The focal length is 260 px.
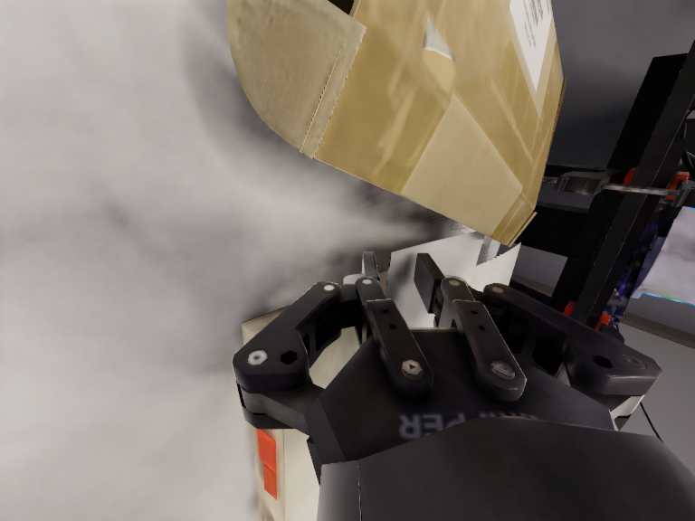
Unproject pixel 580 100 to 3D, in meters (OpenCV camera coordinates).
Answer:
(0.922, -0.632, 1.043)

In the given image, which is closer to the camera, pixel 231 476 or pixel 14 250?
pixel 14 250

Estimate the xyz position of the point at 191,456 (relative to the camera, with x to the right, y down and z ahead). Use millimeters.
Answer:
(-95, 119, 160)

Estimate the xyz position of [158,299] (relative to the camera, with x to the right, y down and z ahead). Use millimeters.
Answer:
(-85, 18, 119)

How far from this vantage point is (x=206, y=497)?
0.181 metres

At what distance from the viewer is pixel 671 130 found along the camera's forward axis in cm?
27.7

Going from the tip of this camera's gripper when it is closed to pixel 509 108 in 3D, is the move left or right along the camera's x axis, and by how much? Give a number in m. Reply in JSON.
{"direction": "right", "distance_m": 0.066}

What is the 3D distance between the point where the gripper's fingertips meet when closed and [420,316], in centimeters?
6.8

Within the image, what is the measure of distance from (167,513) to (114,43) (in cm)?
24.2

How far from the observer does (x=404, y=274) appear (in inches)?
7.00

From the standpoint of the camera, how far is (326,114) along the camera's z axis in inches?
3.17

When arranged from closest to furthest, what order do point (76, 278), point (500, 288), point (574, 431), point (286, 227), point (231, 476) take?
point (574, 431) → point (76, 278) → point (500, 288) → point (286, 227) → point (231, 476)

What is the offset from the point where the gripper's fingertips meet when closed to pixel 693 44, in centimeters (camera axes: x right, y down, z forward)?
(30.2, -21.1, 8.0)

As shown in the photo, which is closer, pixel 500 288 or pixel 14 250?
pixel 14 250

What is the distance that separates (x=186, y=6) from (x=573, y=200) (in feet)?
5.896

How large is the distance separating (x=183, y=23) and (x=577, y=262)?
60.1 cm

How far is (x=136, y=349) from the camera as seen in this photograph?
0.120 meters

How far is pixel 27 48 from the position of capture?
0.075m

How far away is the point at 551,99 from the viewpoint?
0.217 meters

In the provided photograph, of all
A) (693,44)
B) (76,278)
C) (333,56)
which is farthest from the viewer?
(693,44)

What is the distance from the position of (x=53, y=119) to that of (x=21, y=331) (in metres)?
0.073

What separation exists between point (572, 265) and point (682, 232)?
0.132 m

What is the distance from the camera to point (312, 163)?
149 mm

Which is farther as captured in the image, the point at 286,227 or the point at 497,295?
the point at 286,227

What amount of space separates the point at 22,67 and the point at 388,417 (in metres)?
0.141

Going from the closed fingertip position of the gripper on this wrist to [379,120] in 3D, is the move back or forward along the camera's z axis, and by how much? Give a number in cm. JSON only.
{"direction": "back", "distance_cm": 7.9}

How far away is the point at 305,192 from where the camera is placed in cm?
15.2
